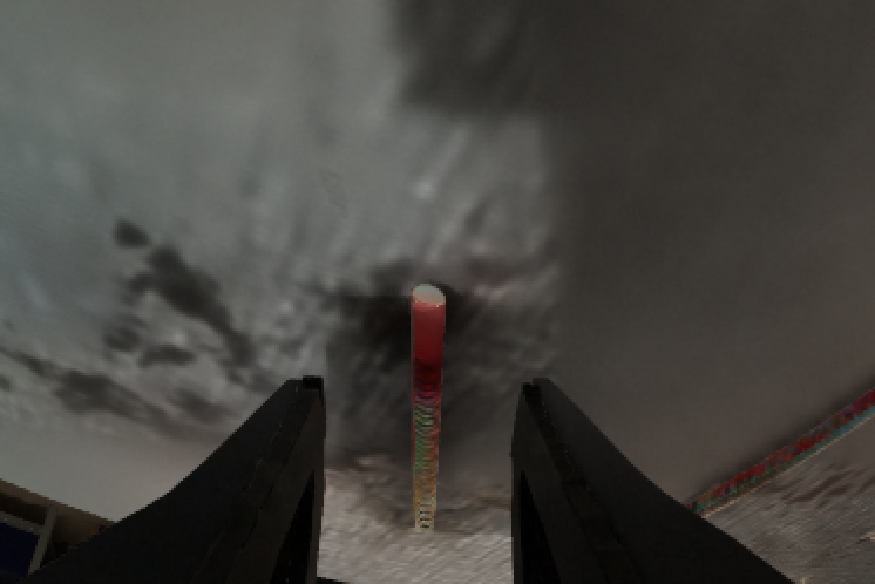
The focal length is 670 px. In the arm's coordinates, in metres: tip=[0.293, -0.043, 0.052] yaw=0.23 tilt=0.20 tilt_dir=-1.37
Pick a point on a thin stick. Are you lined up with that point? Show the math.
Thin stick: pixel (428, 439)
Going straight down, the gripper lands at: (420, 371)
Offset right in the image ~ 0.001 m
Offset up in the image ~ -0.021 m
Image right, in the arm's axes = (cos(yaw), sin(yaw)) = (cos(0.23), sin(0.23)) = (0.974, 0.228)
Image up, in the arm's axes = (-sin(yaw), cos(yaw)) = (-0.228, 0.974)
Move = offset right * image right + offset up * image up = 0.001 * (0.974, 0.228) + (-0.021) * (-0.228, 0.974) = (0.006, -0.020) m
New position = tip + move = (0.293, -0.043) + (0.006, -0.020) = (0.299, -0.063) m
Length of the move = sqrt(0.006**2 + (-0.020)**2) = 0.021 m
Lined up (within 0.02 m)? 0.021 >= 0.02, so no
